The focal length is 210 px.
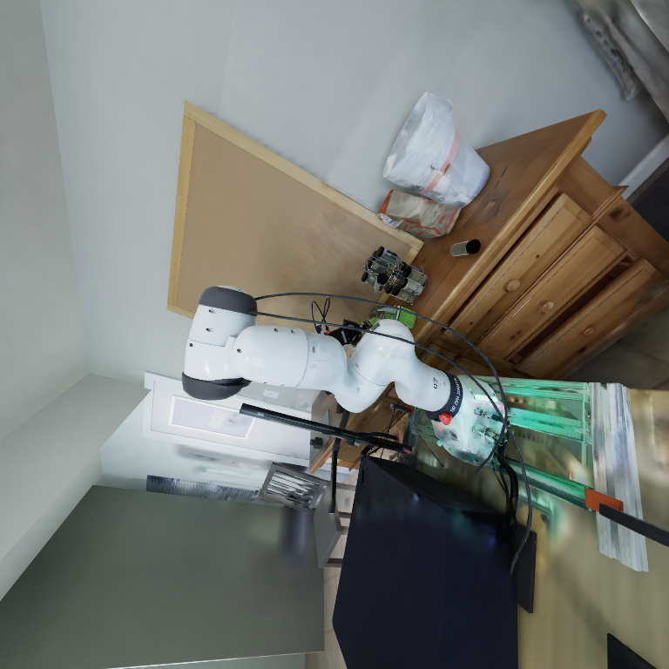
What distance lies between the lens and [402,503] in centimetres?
50.8

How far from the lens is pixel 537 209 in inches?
25.81

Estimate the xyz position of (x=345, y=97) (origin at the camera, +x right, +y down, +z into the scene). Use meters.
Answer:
(0.043, -0.939, 0.844)

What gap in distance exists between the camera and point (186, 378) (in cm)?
36.4

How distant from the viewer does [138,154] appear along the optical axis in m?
0.90

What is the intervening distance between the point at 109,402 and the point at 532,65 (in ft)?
9.06

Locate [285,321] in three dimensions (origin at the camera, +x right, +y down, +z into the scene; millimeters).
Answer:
(-285, -73, 1230)

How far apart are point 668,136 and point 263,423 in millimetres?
2882

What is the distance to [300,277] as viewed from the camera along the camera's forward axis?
1097 mm

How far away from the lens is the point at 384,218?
92.0 centimetres

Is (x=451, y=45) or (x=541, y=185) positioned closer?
(x=541, y=185)

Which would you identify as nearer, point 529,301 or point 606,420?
point 606,420

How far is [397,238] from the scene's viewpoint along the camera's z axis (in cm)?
100.3

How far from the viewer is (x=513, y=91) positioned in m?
0.86

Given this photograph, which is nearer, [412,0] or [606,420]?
[606,420]

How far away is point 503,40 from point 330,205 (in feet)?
2.76

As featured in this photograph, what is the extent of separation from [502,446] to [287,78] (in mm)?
1374
